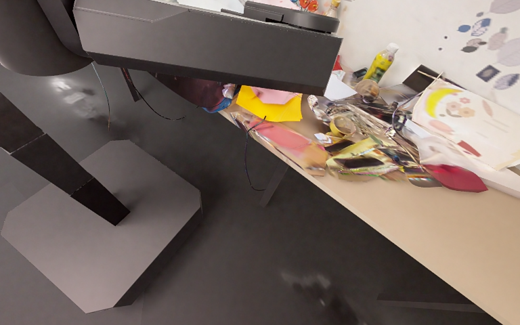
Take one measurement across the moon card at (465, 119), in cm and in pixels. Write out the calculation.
Physical size ≈ 18.0 cm
Edge pixels: (453, 141), (479, 96)
Size in the image = √((479 − 453)² + (141 − 96)²) = 52 px
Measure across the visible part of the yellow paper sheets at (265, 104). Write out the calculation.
Physical size ≈ 20.7 cm
Edge pixels: (237, 100), (300, 109)
Size in the image = √((300 − 237)² + (109 − 100)²) = 64 px
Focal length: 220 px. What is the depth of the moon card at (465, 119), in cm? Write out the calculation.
Depth = focal length × physical size ÷ size in the image = 220 × 18.0 ÷ 52 = 76.2 cm
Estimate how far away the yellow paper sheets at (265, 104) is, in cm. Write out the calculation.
Depth = focal length × physical size ÷ size in the image = 220 × 20.7 ÷ 64 = 71.2 cm
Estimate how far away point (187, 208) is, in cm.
103.6
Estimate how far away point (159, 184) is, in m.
1.072
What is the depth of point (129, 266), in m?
0.880
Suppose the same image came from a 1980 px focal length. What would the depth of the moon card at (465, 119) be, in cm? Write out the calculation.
Depth = focal length × physical size ÷ size in the image = 1980 × 18.0 ÷ 52 = 685.4 cm
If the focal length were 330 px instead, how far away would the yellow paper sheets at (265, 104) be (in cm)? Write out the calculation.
Depth = focal length × physical size ÷ size in the image = 330 × 20.7 ÷ 64 = 106.7 cm
